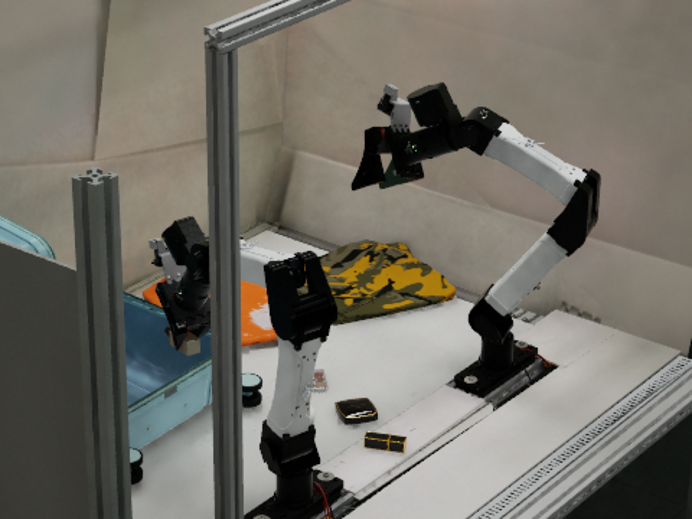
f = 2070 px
what depth is point (x=222, y=498) at
Use feet. Return JSON.
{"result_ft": 9.4}
What's the distance to the black square compact at (x=361, y=407) from the camera position? Use feet. Return JSON.
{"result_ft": 12.5}
How much distance separates the camera from point (x=42, y=244)? Use feet. Return JSON.
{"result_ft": 10.8}
what's the real distance the black square compact at (x=361, y=407) to point (x=129, y=35)
Use feet. Return JSON.
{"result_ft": 2.9}
Give the 3D distance separating point (x=327, y=222) and point (x=140, y=81). Use feet. Return JSON.
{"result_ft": 2.0}
Can you estimate how far point (x=428, y=366) is from point (x=42, y=244)? Use feet. Return JSON.
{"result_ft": 3.2}
please estimate depth for point (x=428, y=366)
Use feet. Return JSON.
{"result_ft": 13.1}
Measure point (x=319, y=225) to point (x=222, y=498), straight line. Use feet. Return JSON.
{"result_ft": 5.7}
